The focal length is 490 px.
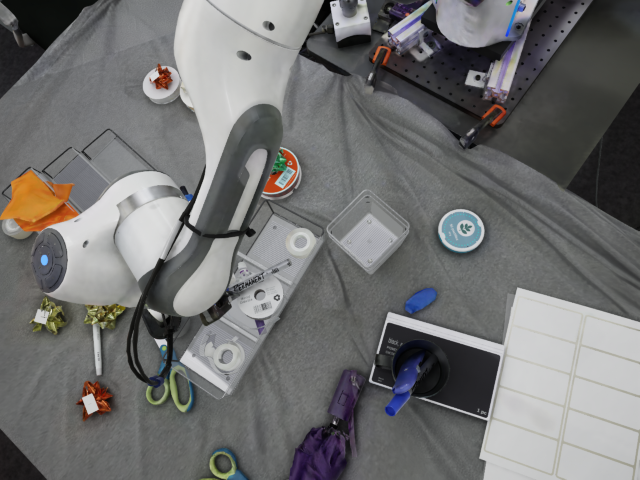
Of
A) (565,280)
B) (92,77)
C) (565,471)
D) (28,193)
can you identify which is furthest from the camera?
(92,77)

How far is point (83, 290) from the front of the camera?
530mm

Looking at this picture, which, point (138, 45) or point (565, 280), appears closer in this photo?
point (565, 280)

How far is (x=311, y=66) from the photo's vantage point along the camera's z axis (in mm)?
1024

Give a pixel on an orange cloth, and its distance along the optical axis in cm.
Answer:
[45, 208], 86.6 cm

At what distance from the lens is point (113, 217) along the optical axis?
0.53 meters

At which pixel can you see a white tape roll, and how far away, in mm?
(231, 345), 840 mm

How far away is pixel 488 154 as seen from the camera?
896 mm

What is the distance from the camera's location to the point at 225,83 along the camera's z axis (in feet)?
1.38

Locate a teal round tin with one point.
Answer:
(466, 238)

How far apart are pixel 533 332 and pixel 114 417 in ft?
2.38

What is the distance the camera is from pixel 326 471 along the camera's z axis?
732 millimetres

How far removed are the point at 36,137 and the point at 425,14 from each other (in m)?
0.86

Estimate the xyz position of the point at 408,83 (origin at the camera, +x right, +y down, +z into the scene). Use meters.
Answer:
(0.176, -0.312, 0.977)

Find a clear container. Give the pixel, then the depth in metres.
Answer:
[358, 228], 0.870 metres

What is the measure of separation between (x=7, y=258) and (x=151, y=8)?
2.100 ft

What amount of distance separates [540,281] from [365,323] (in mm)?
302

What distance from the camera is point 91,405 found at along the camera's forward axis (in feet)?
2.75

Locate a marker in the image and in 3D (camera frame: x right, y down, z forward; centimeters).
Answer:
(270,271), at (-8.5, 5.3, 83.3)

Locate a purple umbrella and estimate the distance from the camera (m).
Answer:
(328, 445), 0.746 m

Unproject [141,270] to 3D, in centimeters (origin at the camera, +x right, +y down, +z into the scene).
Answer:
(-18.6, 3.1, 51.0)

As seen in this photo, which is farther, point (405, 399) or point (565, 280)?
point (565, 280)

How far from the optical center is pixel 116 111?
3.476 feet
